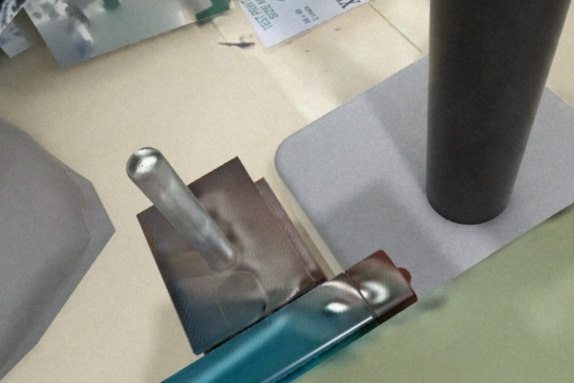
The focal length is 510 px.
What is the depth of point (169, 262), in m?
0.196
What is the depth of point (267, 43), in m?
1.467
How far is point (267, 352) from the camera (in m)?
0.164
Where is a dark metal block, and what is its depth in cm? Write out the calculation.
Position in the image: (242, 232)
Edge pixels: (155, 262), (272, 191)
Size in pixels = √((272 - 155)² + (262 - 191)²) = 137 px
Physical size ≈ 5.4 cm
Distance from the camera = focal length · physical size / size in pixels = 510 · 5.4 / 137 = 20.1 cm
